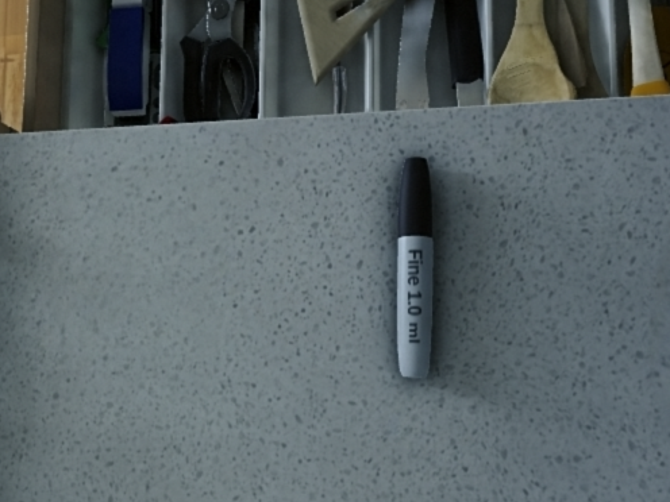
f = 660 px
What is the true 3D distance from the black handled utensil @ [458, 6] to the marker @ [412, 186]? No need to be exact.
25 cm
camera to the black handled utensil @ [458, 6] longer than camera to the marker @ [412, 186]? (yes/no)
Yes
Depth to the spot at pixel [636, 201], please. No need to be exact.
43 cm
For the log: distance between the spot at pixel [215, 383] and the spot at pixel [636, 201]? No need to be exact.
29 cm
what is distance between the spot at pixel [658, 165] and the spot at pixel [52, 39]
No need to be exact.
50 cm
